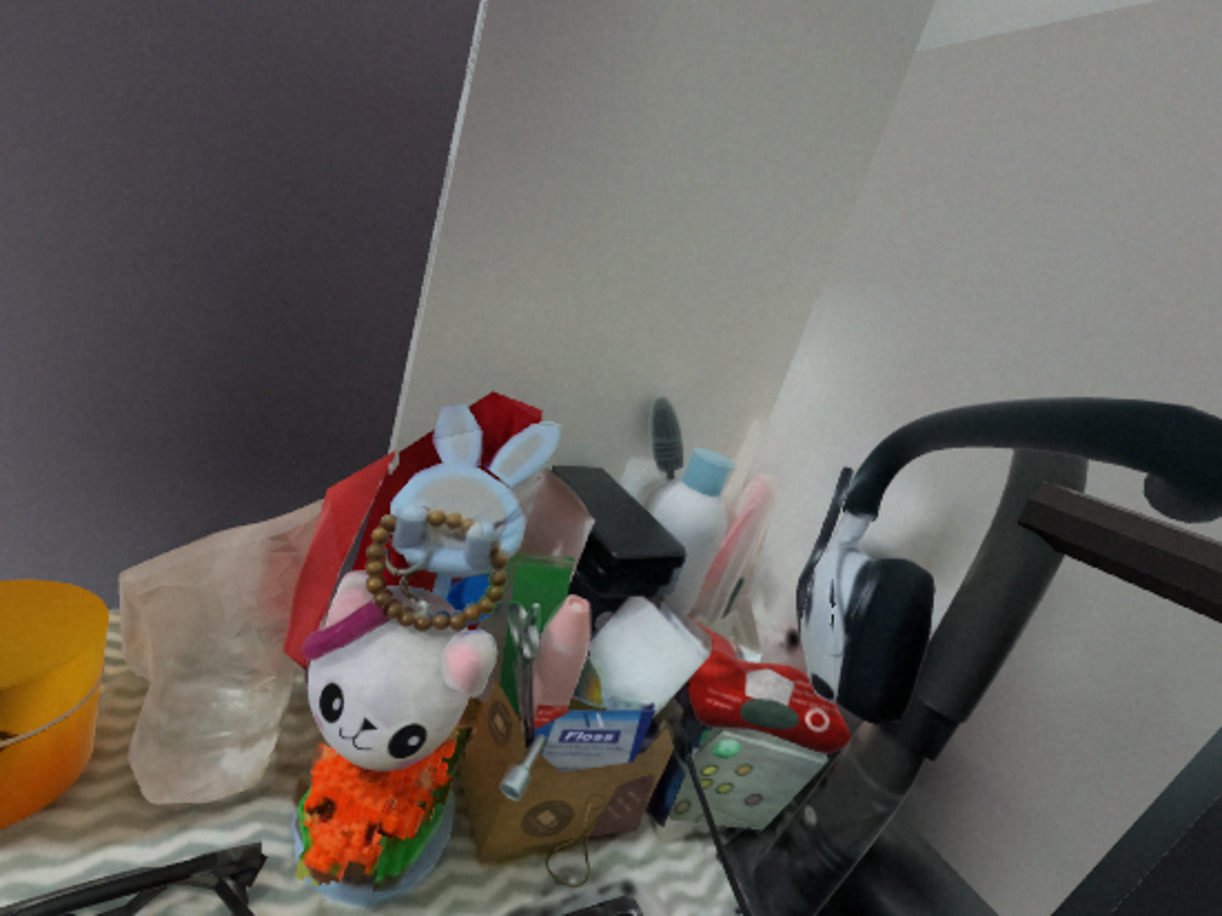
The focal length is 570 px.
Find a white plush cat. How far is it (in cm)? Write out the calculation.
Position in the image: (364, 699)
Edge pixels: (322, 734), (494, 643)
Apparent size = √((494 − 322)² + (734 − 643)²) = 195 px
True size ≈ 9.4 cm
Depth = focal length × true size / apparent size = 570 × 9.4 / 195 = 27.5 cm
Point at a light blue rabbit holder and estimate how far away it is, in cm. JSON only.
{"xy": [457, 482], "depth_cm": 33.4}
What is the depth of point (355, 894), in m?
0.334
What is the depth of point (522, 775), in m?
0.316
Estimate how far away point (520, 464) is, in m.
0.369
